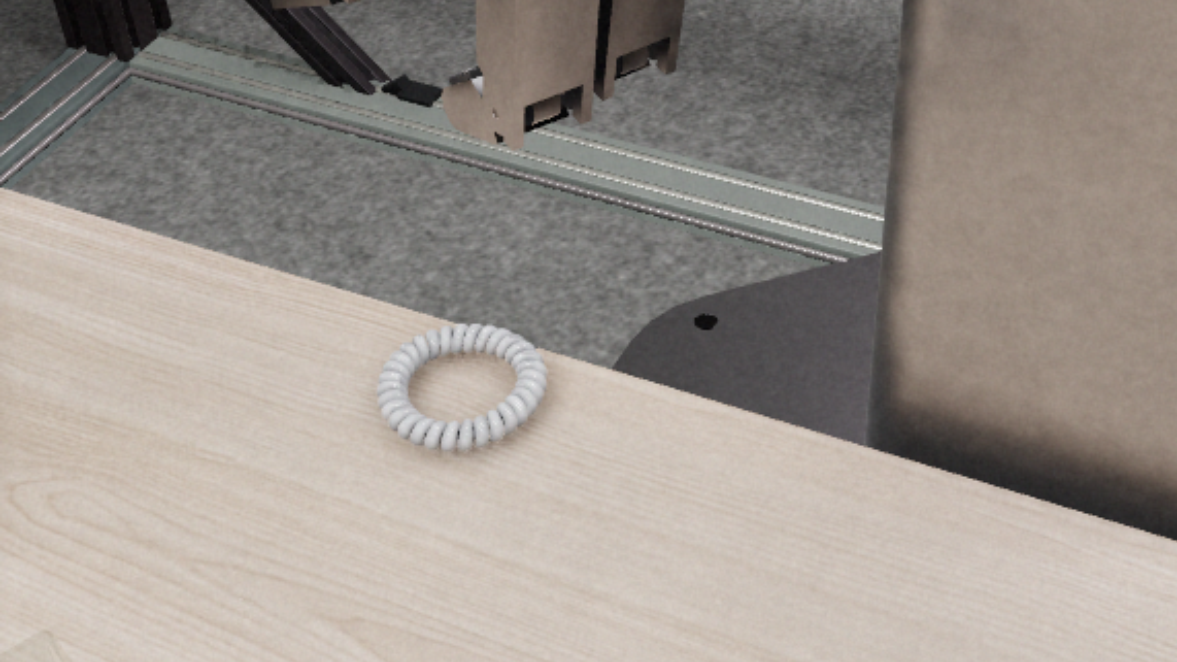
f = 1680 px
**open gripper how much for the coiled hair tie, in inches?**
2.1

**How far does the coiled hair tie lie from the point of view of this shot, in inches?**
20.7

